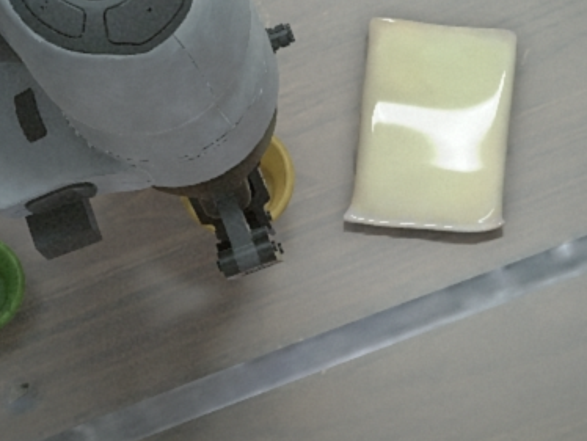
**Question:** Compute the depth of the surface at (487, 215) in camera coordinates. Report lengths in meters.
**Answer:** 1.27 m.

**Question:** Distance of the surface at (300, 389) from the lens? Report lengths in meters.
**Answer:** 1.27 m.

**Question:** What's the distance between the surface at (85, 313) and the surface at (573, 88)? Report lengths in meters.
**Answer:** 0.27 m.

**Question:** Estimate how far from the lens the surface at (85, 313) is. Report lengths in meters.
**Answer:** 1.29 m.

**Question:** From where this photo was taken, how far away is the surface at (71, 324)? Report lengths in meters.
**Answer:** 1.29 m.

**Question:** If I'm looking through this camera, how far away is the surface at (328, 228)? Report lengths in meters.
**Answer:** 1.29 m.

